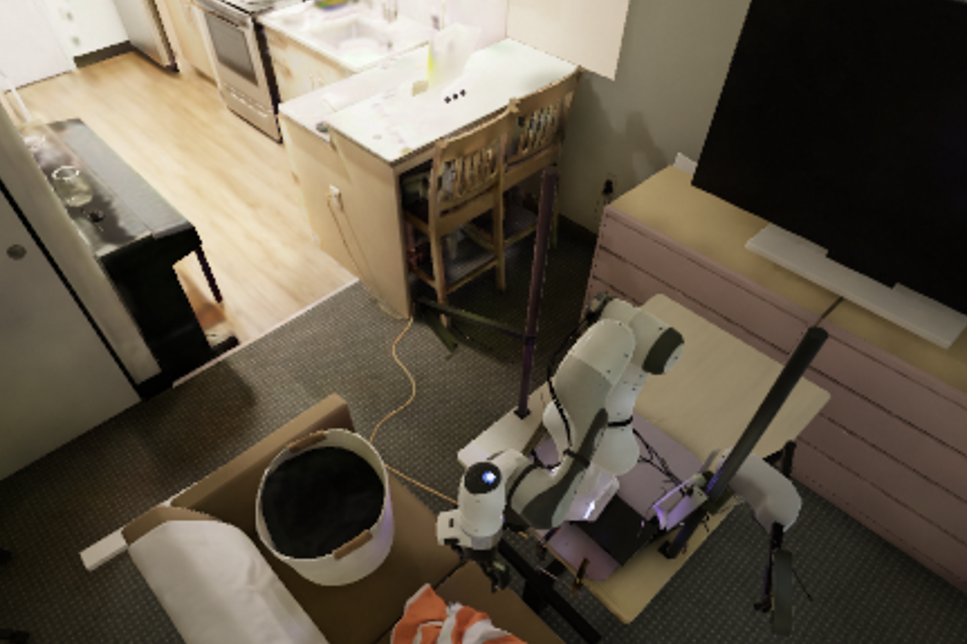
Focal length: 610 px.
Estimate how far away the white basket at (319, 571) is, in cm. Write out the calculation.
Physical span ~ 47.0 cm
Opposite edges: (313, 433), (332, 585)
Span in the image = sqrt((332 - 313)**2 + (585 - 433)**2) = 153 px
Distance from the camera = focal length * physical span / span in the image = 610 * 47.0 / 153 = 187.4 cm
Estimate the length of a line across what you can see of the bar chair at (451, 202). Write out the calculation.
Physical span ~ 44.5 cm
Opposite edges: (415, 200), (502, 207)
Span in the image = sqrt((502 - 415)**2 + (207 - 200)**2) = 87 px
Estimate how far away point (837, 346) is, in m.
2.169
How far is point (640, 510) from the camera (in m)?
1.776
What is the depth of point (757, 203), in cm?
237.4
